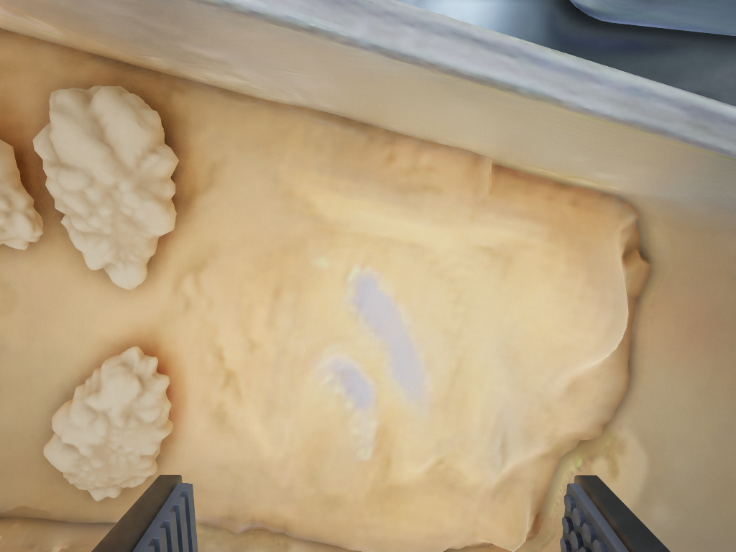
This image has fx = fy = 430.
The point at (x=496, y=387) lies at roughly 285 mm from the camera.
The depth of the point at (x=425, y=331) minus the depth of the point at (x=508, y=241) comes out to 39 mm.
The direct distance between the point at (x=425, y=331) and the point at (x=17, y=206) works out to 230 mm.
The depth of the point at (x=562, y=425) minus the depth of the point at (x=17, y=206) comes out to 95 mm.
The estimated distance from the point at (x=562, y=425) to the point at (x=422, y=307) is 124 mm.
